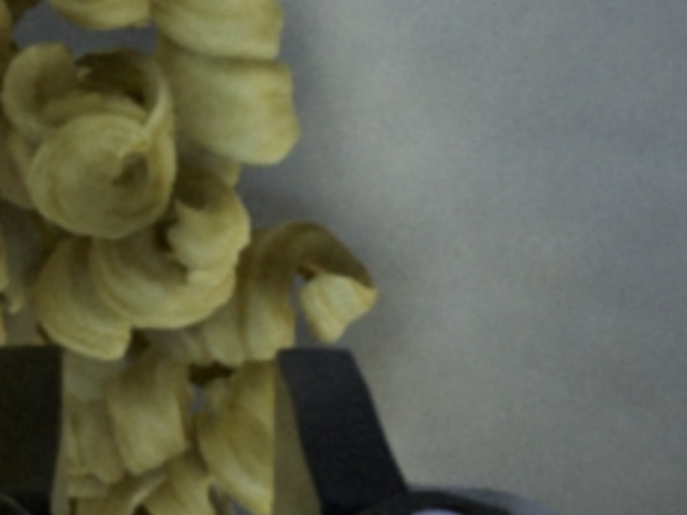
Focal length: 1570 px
closer one (point (292, 474), point (620, 418)): point (292, 474)
closer one (point (590, 61), point (13, 340)): point (590, 61)
depth reading for point (245, 236) (cm): 17.9
point (292, 474) to point (13, 340) straight line (cm): 7.3
range to point (370, 305) (cm): 19.0
point (251, 284) camera depth (cm): 19.3
